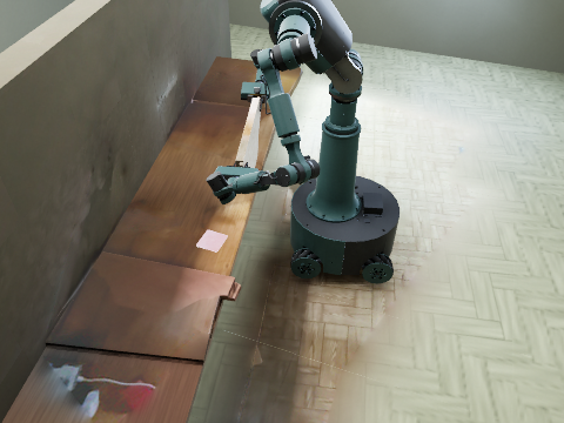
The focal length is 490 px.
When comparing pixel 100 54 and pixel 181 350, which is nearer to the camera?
pixel 181 350

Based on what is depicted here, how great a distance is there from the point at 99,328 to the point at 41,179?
49.4 cm

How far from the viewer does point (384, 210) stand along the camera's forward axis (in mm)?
2191

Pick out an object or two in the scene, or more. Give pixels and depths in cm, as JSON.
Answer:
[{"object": "pink square", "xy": [209, 241], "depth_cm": 186.7}, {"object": "light wooden board", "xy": [252, 122], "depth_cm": 198.5}]

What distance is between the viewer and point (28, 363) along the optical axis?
143.7 centimetres

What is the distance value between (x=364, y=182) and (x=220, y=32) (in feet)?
5.09

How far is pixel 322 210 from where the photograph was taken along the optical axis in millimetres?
2140

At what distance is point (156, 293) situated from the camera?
1641 mm

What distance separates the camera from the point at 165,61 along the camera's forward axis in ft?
7.45

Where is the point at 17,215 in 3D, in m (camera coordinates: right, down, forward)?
(-0.712, 0.011, 1.315)

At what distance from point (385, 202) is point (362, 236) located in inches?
10.38

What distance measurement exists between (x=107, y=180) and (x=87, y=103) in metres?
0.31

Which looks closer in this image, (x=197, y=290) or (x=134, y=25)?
(x=197, y=290)

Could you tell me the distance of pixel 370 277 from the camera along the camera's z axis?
217.4 centimetres

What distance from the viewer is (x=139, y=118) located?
2.04 metres

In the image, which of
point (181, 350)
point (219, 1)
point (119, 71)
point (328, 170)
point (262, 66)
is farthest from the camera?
point (219, 1)

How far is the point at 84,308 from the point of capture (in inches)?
62.85

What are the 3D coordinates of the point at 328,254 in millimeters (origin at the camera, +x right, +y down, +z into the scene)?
(201, 186, 2109)
